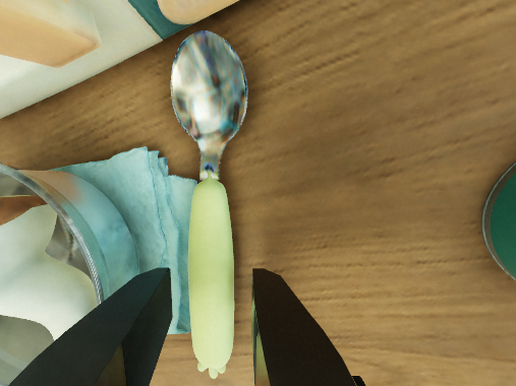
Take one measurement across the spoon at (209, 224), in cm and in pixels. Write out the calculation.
Real span: about 14.1 cm
Edge pixels: (209, 31), (209, 372)
Apparent span = 372 - 31 = 341 px
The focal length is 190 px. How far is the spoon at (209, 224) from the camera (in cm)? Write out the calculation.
Distance = focal length * real span / apparent span = 190 * 14.1 / 341 = 7.9 cm
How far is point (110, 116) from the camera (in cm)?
9.4
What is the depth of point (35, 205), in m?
0.08
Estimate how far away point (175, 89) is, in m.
0.07
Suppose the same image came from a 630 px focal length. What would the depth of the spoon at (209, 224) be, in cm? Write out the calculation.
Distance = focal length * real span / apparent span = 630 * 14.1 / 341 = 26.0 cm
